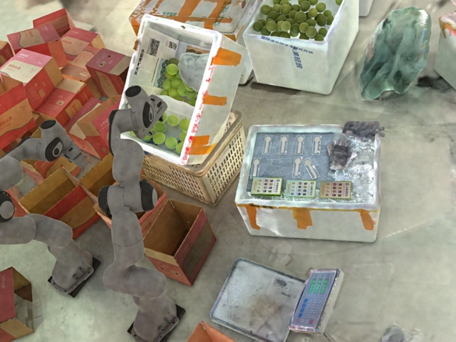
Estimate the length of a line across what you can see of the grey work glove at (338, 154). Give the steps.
Physical size ≈ 11.3 cm
Edge pixels: (329, 156), (355, 152)
Size in the image = √((355 - 329)² + (156 - 152)²) = 26 px
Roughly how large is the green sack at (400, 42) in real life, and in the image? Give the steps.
Physical size ≈ 46.3 cm
Edge pixels: (387, 90), (410, 6)
Size in the image = √((410 - 387)² + (90 - 6)²) = 87 px
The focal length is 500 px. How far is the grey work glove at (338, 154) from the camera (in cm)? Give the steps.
Distance from the camera = focal length · physical size / size in the image = 500 · 11.3 / 26 = 217.3 cm
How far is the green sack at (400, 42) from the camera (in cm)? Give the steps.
Distance from the camera = focal length · physical size / size in the image = 500 · 46.3 / 87 = 266.1 cm
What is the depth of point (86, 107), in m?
2.871
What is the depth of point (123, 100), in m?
2.354
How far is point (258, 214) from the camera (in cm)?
216.4
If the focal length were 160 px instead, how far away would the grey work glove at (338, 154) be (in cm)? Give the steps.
Distance from the camera = focal length · physical size / size in the image = 160 · 11.3 / 26 = 69.5 cm
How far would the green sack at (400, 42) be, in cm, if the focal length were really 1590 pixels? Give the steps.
Distance from the camera = focal length · physical size / size in the image = 1590 · 46.3 / 87 = 846.2 cm
